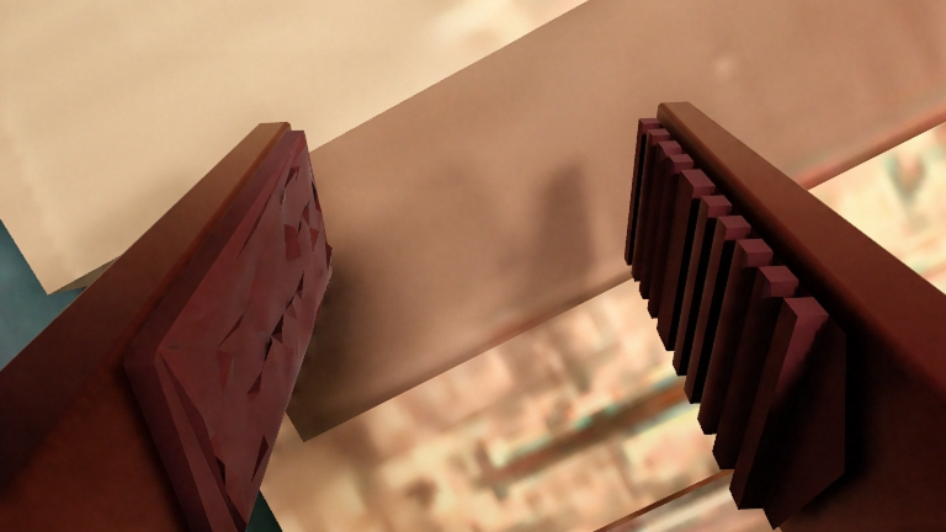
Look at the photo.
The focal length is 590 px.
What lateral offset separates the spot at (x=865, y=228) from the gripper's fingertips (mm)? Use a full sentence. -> The arm's lateral step to align the jaws with the spot at (x=865, y=228) is 71 mm right.
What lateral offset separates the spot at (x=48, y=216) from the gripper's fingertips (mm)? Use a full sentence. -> The arm's lateral step to align the jaws with the spot at (x=48, y=216) is 78 mm left.
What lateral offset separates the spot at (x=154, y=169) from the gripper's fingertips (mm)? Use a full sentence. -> The arm's lateral step to align the jaws with the spot at (x=154, y=169) is 58 mm left.
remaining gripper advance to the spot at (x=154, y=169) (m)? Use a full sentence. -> Along the gripper's pointing direction, the spot at (x=154, y=169) lies ahead of the fingertips by 0.030 m.
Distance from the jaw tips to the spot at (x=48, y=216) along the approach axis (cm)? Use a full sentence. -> Along the tool axis, the spot at (x=48, y=216) sits beyond the tool tip by 2.7 cm.
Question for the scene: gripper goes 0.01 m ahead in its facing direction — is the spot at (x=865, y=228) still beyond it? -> yes
